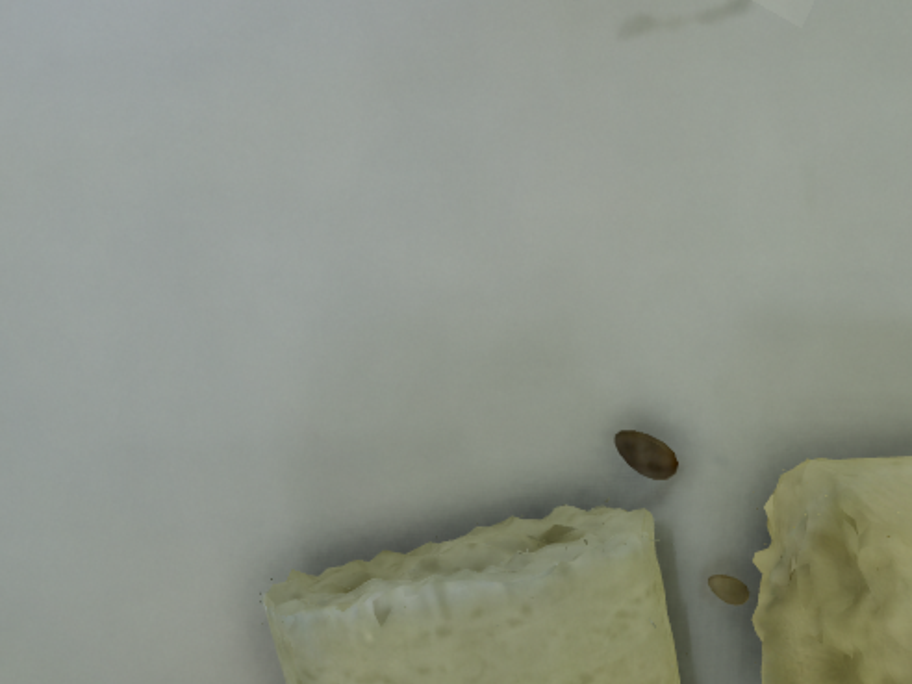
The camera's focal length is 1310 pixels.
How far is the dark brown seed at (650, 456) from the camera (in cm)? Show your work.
Real size ≈ 1.2 cm
Edge pixels: (613, 438), (676, 470)
Size in the image = √((676 − 613)² + (470 − 438)²) = 71 px
Distance = focal length × real size ÷ size in the image = 1310 × 1.2 ÷ 71 = 22.1 cm
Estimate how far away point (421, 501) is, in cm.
23.9
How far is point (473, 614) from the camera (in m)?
0.196
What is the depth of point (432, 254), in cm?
23.4
